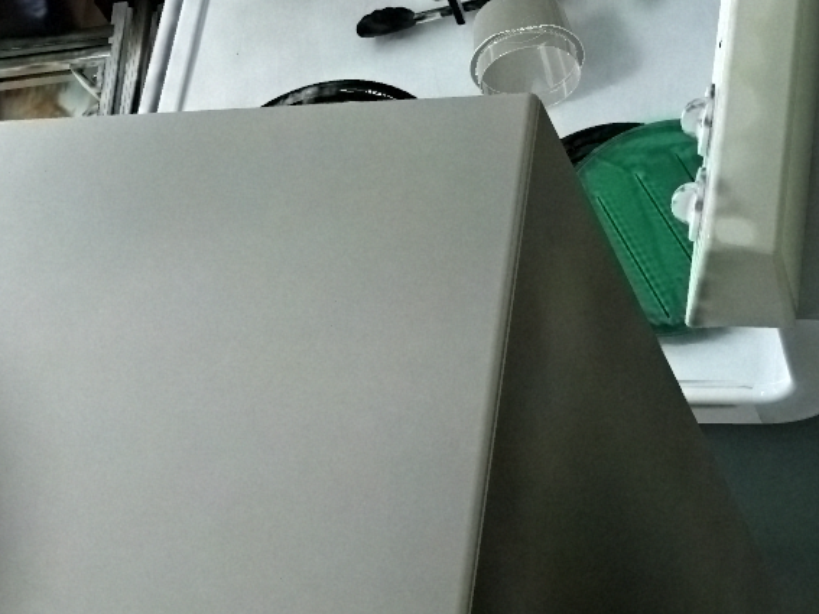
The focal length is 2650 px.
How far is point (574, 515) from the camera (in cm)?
129.4
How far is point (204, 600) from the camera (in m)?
1.187
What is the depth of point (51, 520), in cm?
124.0
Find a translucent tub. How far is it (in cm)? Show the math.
Position in the image: (506, 64)
Opposite edges: (473, 35), (584, 58)
Size in the image = √((584 − 473)² + (58 − 35)²) = 113 px
Physical size ≈ 9.3 cm
Distance = focal length × physical size ÷ size in the image = 2650 × 9.3 ÷ 113 = 218.1 cm
